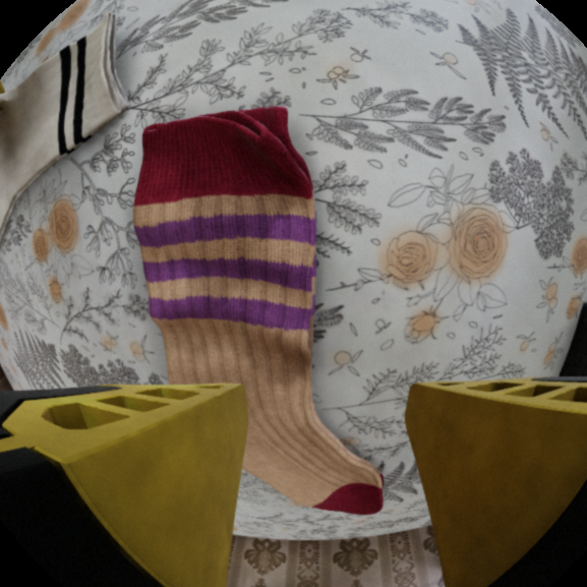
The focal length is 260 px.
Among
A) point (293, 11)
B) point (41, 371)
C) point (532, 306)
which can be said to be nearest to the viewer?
point (293, 11)

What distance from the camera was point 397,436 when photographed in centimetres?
15.9

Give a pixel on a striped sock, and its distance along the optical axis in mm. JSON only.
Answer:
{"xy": [201, 203], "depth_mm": 104}

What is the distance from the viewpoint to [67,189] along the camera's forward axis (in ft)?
0.389

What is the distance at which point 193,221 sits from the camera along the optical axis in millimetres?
105

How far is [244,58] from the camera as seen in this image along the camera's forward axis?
9.0 cm

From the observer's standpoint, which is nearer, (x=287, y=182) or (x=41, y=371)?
(x=287, y=182)

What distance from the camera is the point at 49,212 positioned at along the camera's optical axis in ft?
0.409

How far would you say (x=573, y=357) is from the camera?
117mm

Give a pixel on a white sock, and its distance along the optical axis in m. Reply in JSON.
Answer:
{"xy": [87, 102], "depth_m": 0.090}

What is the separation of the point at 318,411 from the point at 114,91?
0.231 m

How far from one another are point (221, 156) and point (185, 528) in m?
0.117

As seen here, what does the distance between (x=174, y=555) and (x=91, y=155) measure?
18.7 cm

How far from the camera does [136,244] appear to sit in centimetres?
12.8

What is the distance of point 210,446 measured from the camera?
0.040 meters

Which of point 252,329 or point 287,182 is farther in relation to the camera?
point 252,329

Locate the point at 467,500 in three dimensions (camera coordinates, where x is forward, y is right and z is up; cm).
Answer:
(3.0, 3.2, -3.9)

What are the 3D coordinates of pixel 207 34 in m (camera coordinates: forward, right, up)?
(0.084, -0.049, 0.139)

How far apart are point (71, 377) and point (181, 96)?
253mm
